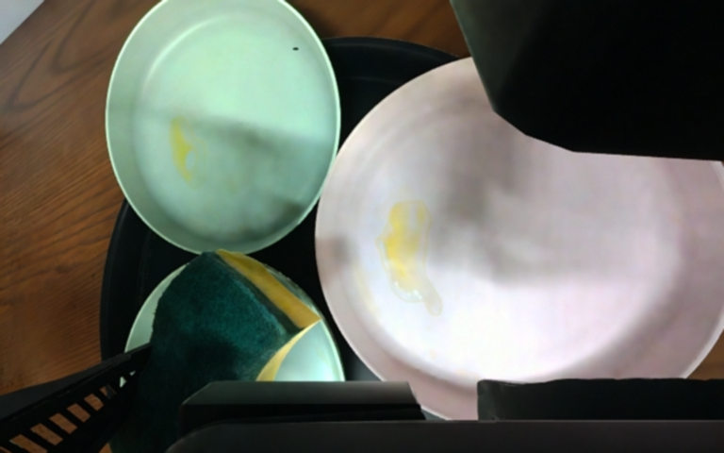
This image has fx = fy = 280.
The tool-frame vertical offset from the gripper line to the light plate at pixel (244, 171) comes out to 11.7cm up.
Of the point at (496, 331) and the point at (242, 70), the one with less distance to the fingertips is the point at (496, 331).
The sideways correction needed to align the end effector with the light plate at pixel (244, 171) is 11.1cm left.
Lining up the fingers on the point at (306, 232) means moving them 6.2cm left and 7.0cm up.
